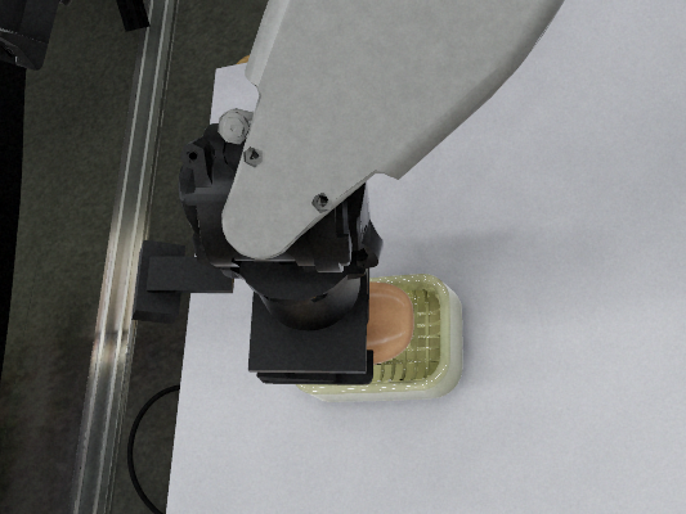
- does pixel [581, 68] exceed 100cm in distance from the camera
a: Yes b: No
- b
- Based on this photo, what's the distance between pixel [653, 122] and pixel [677, 251]?
a: 10.0cm b: 7.1cm
- a
- Which is closest to the camera between pixel [336, 306] and pixel [555, 233]?
a: pixel [336, 306] b: pixel [555, 233]
- a
- From the camera's point of view, is pixel [305, 149] or pixel [373, 463] farther away?
a: pixel [373, 463] b: pixel [305, 149]
- a
- Measure pixel [336, 306] to pixel [305, 149], straight line.
a: 23.1cm b: 14.7cm c: 56.7cm d: 36.2cm
- b
- What's the z-distance of pixel [653, 122] from the camera?
a: 31.7cm b: 17.6cm c: 9.8cm d: 57.1cm
- d
